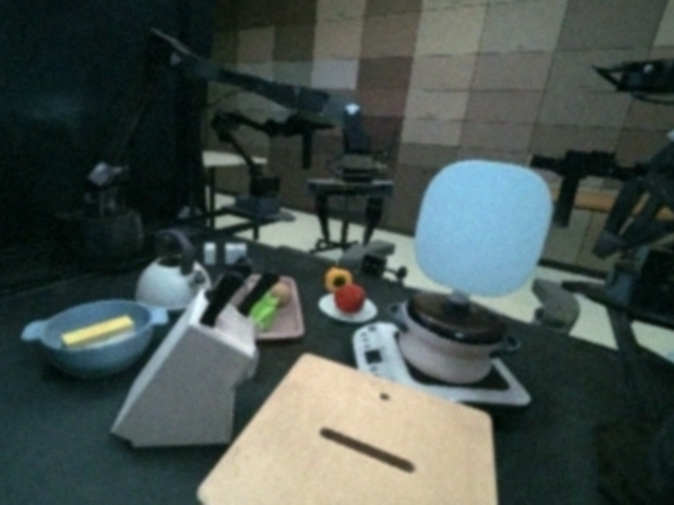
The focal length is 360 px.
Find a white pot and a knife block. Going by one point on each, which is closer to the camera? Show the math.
White pot: at (454, 356), depth ≈ 39.1 cm
Knife block: at (182, 405), depth ≈ 32.3 cm
Comparison: 32.3 < 39.1
Answer: knife block
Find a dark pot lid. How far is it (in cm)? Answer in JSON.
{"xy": [442, 310], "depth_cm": 42.3}
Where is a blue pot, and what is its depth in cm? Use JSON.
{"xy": [51, 329], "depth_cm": 43.6}
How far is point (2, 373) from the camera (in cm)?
41.9
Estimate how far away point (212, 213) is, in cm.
114.9
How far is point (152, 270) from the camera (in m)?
0.58
